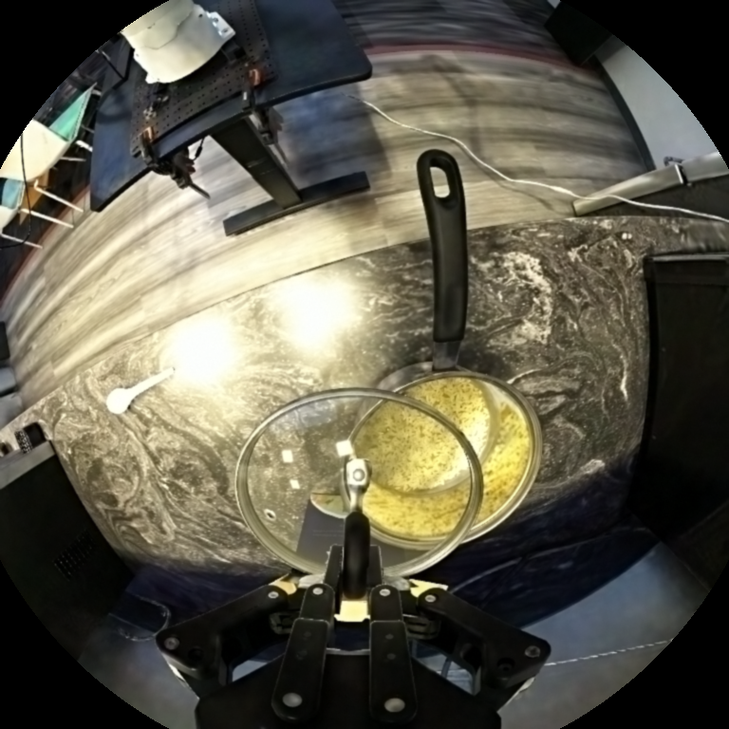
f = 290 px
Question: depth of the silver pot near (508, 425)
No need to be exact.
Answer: About 26 centimeters

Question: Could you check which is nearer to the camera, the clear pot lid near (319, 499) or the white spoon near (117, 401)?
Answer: The clear pot lid

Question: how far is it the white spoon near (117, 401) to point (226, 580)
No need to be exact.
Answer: About 37 centimeters

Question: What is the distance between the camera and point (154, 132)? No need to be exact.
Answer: About 29 centimeters

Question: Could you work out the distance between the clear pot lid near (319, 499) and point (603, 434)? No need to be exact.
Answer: About 42 centimeters

